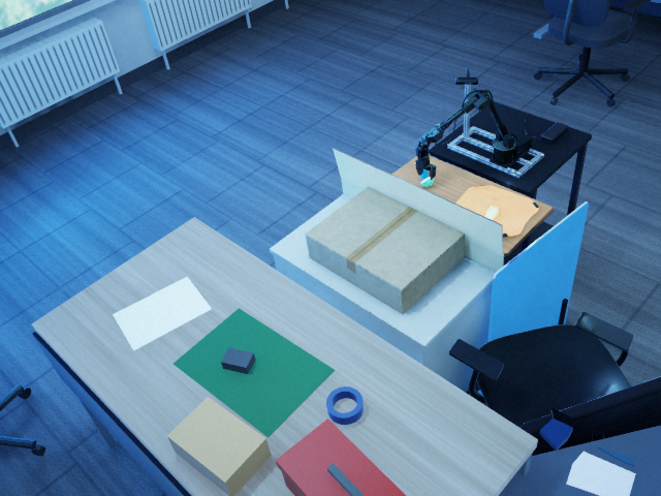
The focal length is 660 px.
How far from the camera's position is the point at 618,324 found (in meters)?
3.115

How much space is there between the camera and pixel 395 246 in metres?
2.517

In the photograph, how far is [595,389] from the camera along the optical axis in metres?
2.284

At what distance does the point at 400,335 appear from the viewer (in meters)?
2.414

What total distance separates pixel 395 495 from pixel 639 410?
908 mm

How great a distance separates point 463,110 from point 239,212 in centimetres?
183.6

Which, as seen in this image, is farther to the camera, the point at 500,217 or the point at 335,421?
the point at 500,217

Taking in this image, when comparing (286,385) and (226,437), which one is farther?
(286,385)

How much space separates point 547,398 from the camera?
2278mm

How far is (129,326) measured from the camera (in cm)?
231.6

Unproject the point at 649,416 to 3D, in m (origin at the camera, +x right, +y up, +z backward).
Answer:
(1.002, -0.531, -2.074)

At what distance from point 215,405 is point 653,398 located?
4.326ft

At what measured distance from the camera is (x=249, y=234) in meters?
3.899

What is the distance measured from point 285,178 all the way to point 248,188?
0.249 m

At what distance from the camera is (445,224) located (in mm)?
2576

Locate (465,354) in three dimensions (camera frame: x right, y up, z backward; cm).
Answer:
(45.7, -36.2, -223.5)

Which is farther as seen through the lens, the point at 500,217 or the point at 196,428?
the point at 500,217
